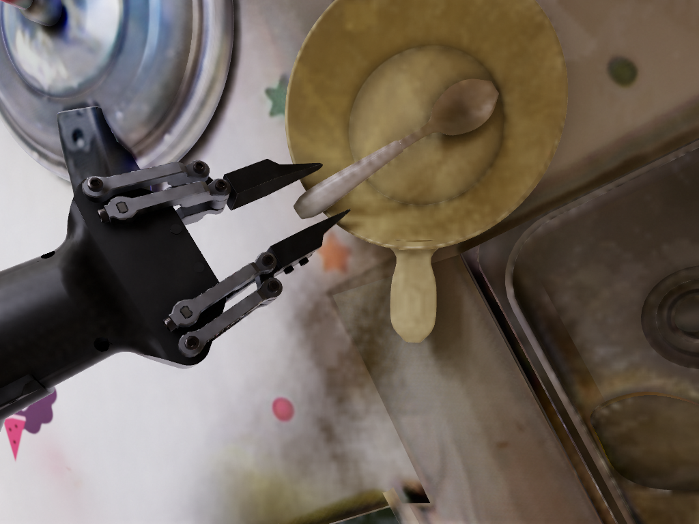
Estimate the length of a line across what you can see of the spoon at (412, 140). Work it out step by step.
Real span ≈ 14.7 cm
Endpoints: (299, 216), (494, 86)
Span in the image = √((494 - 299)² + (216 - 86)²) = 234 px
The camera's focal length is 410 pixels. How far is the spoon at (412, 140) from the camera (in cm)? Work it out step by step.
Depth = focal length · real span / span in the image = 410 · 14.7 / 234 = 25.8 cm
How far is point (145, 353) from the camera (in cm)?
16.8
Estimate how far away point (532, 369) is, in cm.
30.7
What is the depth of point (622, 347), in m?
0.452
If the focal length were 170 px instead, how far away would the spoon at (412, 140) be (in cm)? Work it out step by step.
Depth = focal length · real span / span in the image = 170 · 14.7 / 234 = 10.7 cm
